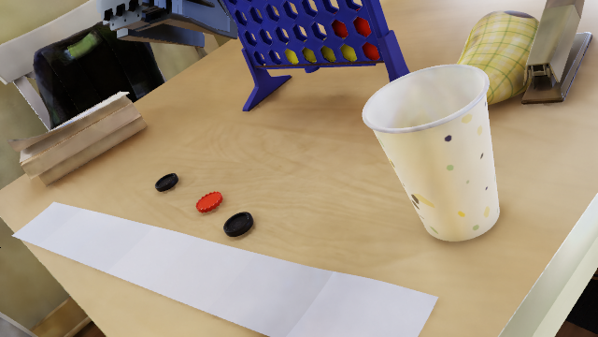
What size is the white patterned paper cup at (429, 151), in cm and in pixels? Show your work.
Physical size ≈ 12.9 cm
Endpoints: (423, 69), (436, 237)
Apparent size = √((436 − 423)² + (237 − 69)²) = 169 px
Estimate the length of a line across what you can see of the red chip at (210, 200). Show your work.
Physical size ≈ 3.1 cm
Endpoints: (197, 209), (221, 194)
Apparent size = √((221 − 197)² + (209 − 194)²) = 28 px
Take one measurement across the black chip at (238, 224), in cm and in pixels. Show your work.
Physical size ≈ 3.2 cm
Endpoints: (224, 231), (253, 217)
Apparent size = √((253 − 224)² + (231 − 217)²) = 32 px
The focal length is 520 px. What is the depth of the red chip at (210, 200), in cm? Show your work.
Distance from the camera = focal length × physical size ÷ apparent size = 520 × 3.1 ÷ 28 = 57.6 cm
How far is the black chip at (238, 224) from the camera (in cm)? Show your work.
Distance from the camera = focal length × physical size ÷ apparent size = 520 × 3.2 ÷ 32 = 52.0 cm
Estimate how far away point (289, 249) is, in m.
0.47
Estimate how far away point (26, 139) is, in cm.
82.4
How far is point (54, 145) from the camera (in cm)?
84.7
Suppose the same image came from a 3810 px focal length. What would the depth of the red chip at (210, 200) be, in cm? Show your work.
Distance from the camera = focal length × physical size ÷ apparent size = 3810 × 3.1 ÷ 28 = 421.8 cm
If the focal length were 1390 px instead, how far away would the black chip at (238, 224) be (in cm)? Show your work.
Distance from the camera = focal length × physical size ÷ apparent size = 1390 × 3.2 ÷ 32 = 139.0 cm
